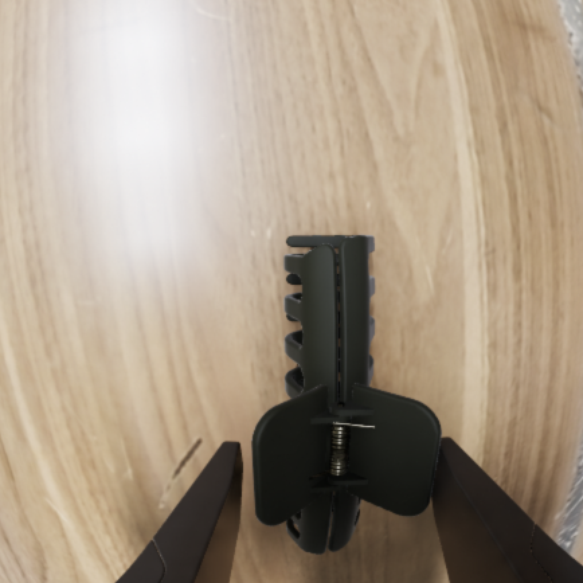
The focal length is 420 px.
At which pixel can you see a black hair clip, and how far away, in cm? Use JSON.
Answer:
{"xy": [312, 457], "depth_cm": 10.1}

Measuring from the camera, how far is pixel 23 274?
0.411 feet

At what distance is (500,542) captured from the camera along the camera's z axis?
0.061 m

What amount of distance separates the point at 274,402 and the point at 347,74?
0.383 ft

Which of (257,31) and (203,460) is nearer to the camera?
(257,31)

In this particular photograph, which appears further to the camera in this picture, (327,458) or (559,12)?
(559,12)

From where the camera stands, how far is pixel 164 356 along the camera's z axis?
5.35 inches

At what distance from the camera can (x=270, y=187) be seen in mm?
131

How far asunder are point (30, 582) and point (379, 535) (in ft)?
0.580

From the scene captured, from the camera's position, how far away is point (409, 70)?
5.12 inches

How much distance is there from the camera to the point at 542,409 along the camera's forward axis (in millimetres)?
160

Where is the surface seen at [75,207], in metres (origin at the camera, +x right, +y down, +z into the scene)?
(-0.072, -0.028, 0.124)

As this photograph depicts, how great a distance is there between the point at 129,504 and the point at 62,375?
0.059 meters

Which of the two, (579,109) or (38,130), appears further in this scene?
(579,109)

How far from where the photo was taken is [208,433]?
14.2cm

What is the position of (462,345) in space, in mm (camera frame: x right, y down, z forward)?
(65, 20, 149)

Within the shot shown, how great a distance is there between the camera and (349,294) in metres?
0.105

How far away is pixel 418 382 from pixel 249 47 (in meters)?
0.134
